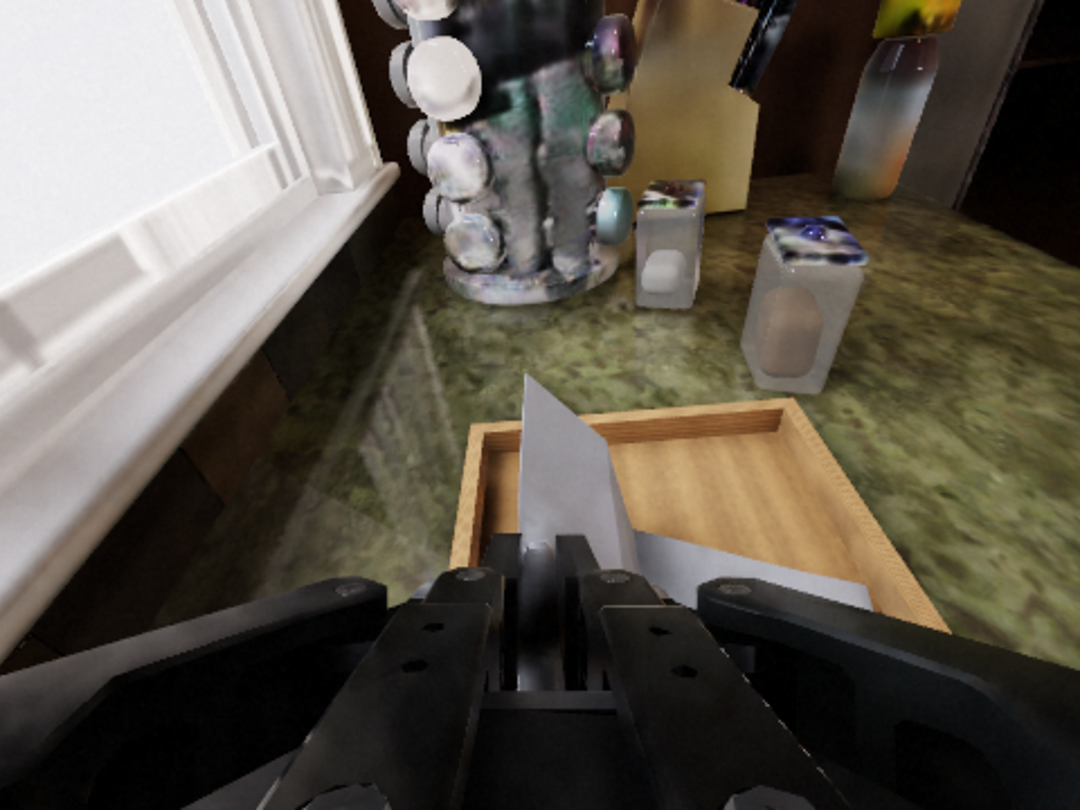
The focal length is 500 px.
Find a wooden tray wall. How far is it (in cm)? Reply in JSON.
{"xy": [880, 552], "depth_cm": 19.7}
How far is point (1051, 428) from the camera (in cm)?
27.0
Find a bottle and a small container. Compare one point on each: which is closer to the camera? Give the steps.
Bottle: at (892, 111), depth ≈ 50.0 cm
Small container: at (658, 282), depth ≈ 40.0 cm
Depths: 40.0 < 50.0
Answer: small container
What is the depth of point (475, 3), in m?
0.33
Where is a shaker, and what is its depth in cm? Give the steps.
Location: (793, 336)
Edges: (784, 393), (822, 216)
Apparent size = √((822 − 784)² + (393 − 216)²) = 181 px
True size ≈ 10.5 cm
Depth = focal length × true size ÷ apparent size = 500 × 10.5 ÷ 181 = 29.0 cm
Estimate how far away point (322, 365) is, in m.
0.41
